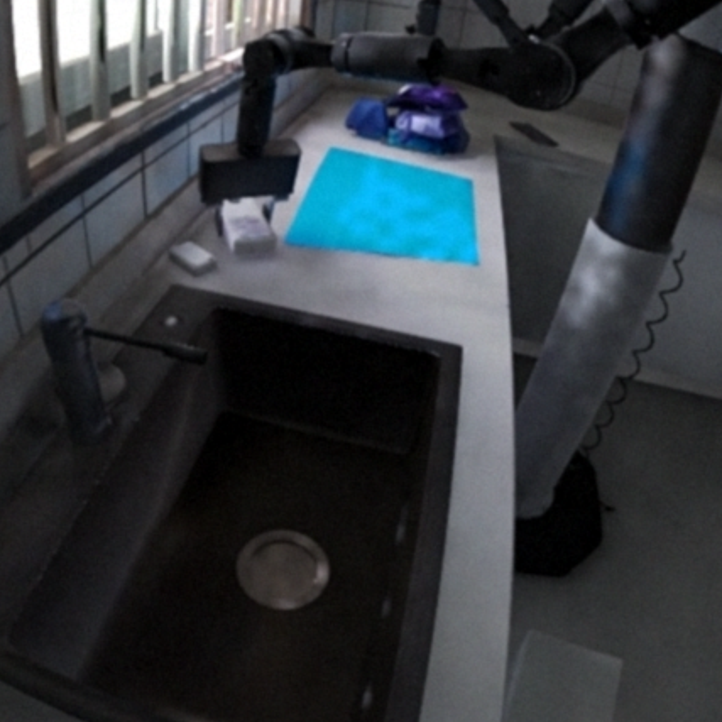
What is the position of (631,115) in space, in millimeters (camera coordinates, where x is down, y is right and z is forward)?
(-424, 486, 897)

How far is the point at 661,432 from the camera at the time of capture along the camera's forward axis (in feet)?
6.026

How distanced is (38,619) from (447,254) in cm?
77.0

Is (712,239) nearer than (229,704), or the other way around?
(229,704)

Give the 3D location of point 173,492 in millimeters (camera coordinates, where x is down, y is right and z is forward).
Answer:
(176, -244, 728)

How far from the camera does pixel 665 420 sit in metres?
1.886

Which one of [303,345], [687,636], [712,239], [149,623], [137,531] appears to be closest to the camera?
[149,623]

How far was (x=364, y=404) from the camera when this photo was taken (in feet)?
2.654

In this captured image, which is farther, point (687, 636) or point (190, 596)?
point (687, 636)

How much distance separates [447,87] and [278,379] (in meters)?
0.933

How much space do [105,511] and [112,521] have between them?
2.6cm

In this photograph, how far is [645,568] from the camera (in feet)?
4.618

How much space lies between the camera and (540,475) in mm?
1379

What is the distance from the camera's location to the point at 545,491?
4.690 feet

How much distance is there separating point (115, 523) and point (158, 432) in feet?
0.401

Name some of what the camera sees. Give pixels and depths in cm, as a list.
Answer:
- tap (92, 430): 53.1 cm

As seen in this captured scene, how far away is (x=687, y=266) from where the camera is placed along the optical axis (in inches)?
66.03

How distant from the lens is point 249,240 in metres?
0.829
